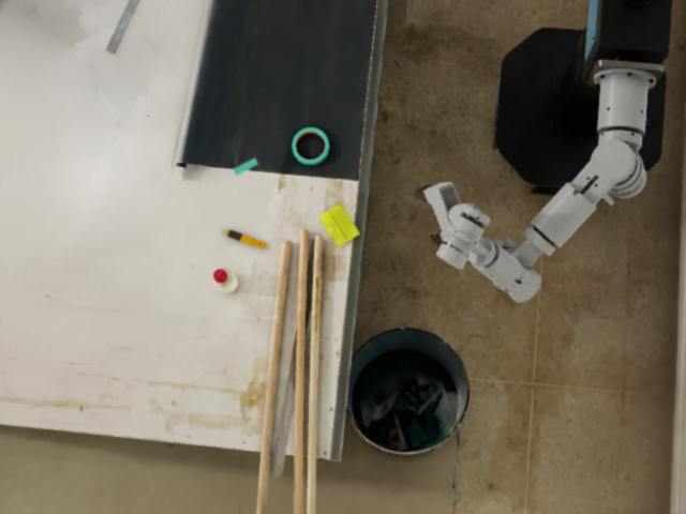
**Question:** The black mat at 248,43 is how far from the camera? Reply in plain English.
**Answer:** Seen from the camera, the black mat at 248,43 lies at a depth of 10.6 feet.

**Question:** Camera-to-pale wooden dowel at 316,262 range? Reply in plain English.
**Answer:** Looking through the camera, the pale wooden dowel at 316,262 is about 10.1 feet away.

**Question:** Would you say the teal tape roll at 326,145 sits under 7 feet away from the camera? True or false?
**Answer:** False.

